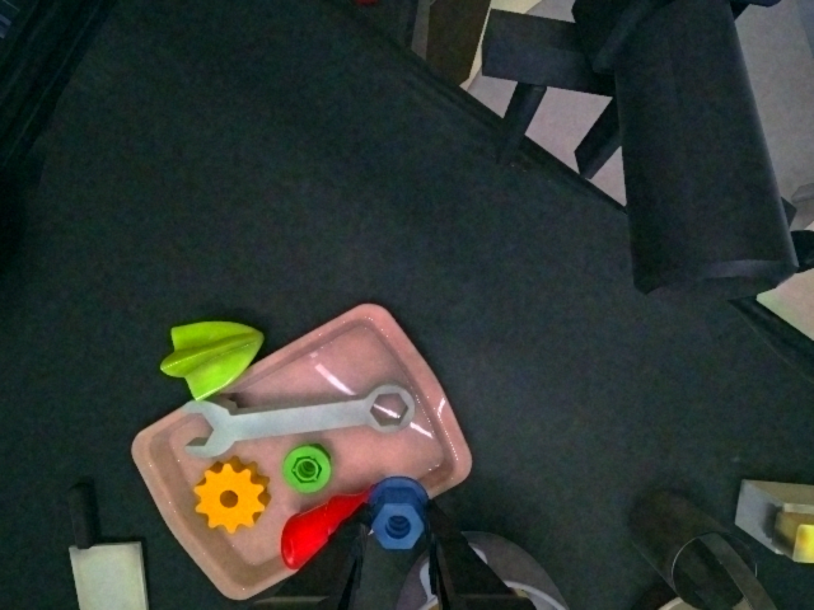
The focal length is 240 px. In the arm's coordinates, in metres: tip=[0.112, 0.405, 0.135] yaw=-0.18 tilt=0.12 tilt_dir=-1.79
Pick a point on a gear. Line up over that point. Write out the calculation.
Gear: at (242, 478)
Spot straight below the gripper: (401, 448)
Error right in the picture ≈ -0.117 m
Error up in the picture ≈ -0.016 m
Picture right, in the arm's axes = (cos(yaw), sin(yaw)) = (cos(-0.18), sin(-0.18)) = (0.984, -0.179)
Picture up, in the arm's axes = (-sin(yaw), cos(yaw)) = (0.179, 0.984)
Move = error right × picture right + error up × picture up = -0.117 × (0.984, -0.179) + (-0.016) × (0.179, 0.984) = (-0.118, 0.005) m
Goal = tip + move = (0.112, 0.405) + (-0.118, 0.005) = (-0.006, 0.410) m
Distance to move = √((-0.118)² + 0.005²) = 0.118 m
Lined up already (within 0.02 m)? 0.118 ≥ 0.02, so no
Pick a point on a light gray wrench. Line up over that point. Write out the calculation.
Light gray wrench: at (284, 414)
Spot straight below the gripper: (401, 448)
Error right in the picture ≈ -0.081 m
Error up in the picture ≈ 0.034 m
Picture right, in the arm's axes = (cos(yaw), sin(yaw)) = (cos(-0.18), sin(-0.18)) = (0.984, -0.179)
Picture up, in the arm's axes = (-sin(yaw), cos(yaw)) = (0.179, 0.984)
Move = error right × picture right + error up × picture up = -0.081 × (0.984, -0.179) + 0.034 × (0.179, 0.984) = (-0.074, 0.048) m
Goal = tip + move = (0.112, 0.405) + (-0.074, 0.048) = (0.038, 0.453) m
Distance to move = √((-0.074)² + 0.048²) = 0.088 m
Lined up already (within 0.02 m)? 0.088 ≥ 0.02, so no
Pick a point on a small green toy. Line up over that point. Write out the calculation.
Small green toy: at (303, 478)
Spot straight below the gripper: (401, 448)
Error right in the picture ≈ -0.071 m
Error up in the picture ≈ -0.014 m
Picture right, in the arm's axes = (cos(yaw), sin(yaw)) = (cos(-0.18), sin(-0.18)) = (0.984, -0.179)
Picture up, in the arm's axes = (-sin(yaw), cos(yaw)) = (0.179, 0.984)
Move = error right × picture right + error up × picture up = -0.071 × (0.984, -0.179) + (-0.014) × (0.179, 0.984) = (-0.072, -0.001) m
Goal = tip + move = (0.112, 0.405) + (-0.072, -0.001) = (0.040, 0.404) m
Distance to move = √((-0.072)² + (-0.001)²) = 0.072 m
Lined up already (within 0.02 m)? 0.072 ≥ 0.02, so no
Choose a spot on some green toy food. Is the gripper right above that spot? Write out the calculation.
Green toy food: at (201, 345)
Spot straight below the gripper: (401, 448)
Error right in the picture ≈ -0.130 m
Error up in the picture ≈ 0.085 m
Picture right, in the arm's axes = (cos(yaw), sin(yaw)) = (cos(-0.18), sin(-0.18)) = (0.984, -0.179)
Picture up, in the arm's axes = (-sin(yaw), cos(yaw)) = (0.179, 0.984)
Move = error right × picture right + error up × picture up = -0.130 × (0.984, -0.179) + 0.085 × (0.179, 0.984) = (-0.113, 0.107) m
Goal = tip + move = (0.112, 0.405) + (-0.113, 0.107) = (-0.001, 0.512) m
Distance to move = √((-0.113)² + 0.107²) = 0.156 m
Lined up (within 0.02 m)? 0.156 ≥ 0.02, so no
